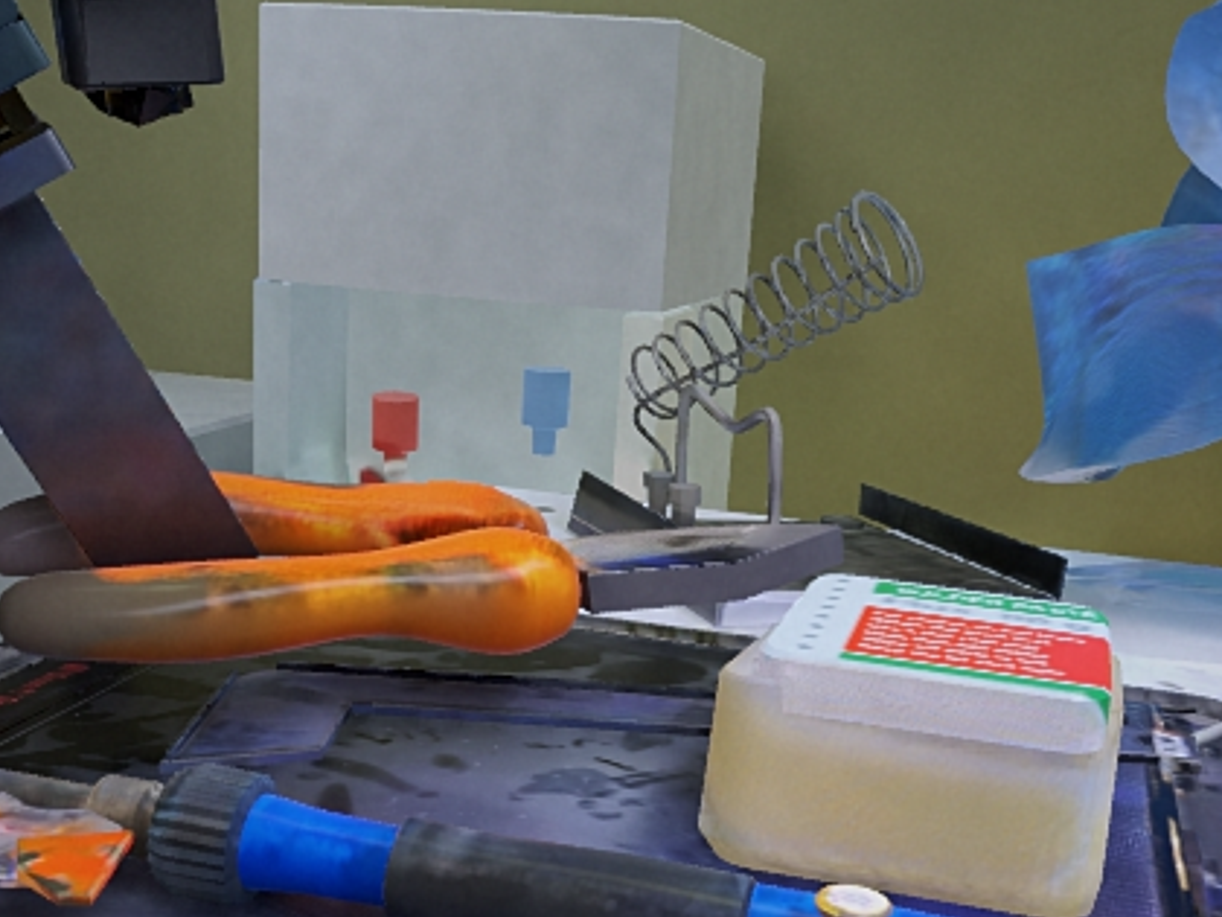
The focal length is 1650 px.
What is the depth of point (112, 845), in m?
0.201
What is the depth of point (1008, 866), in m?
0.225
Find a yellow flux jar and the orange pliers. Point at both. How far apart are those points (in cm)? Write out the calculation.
Yellow flux jar: pixel (784, 810), depth: about 23.2 cm
Orange pliers: pixel (423, 554), depth: about 27.5 cm
Offset across the image: about 6.8 cm
Depth offset = 27.5 - 23.2 = 4.3 cm
Total distance = sqrt(offset across the image^2 + depth offset^2) = sqrt(6.8^2 + 4.3^2) = 8.0 cm
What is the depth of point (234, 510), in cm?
28.9
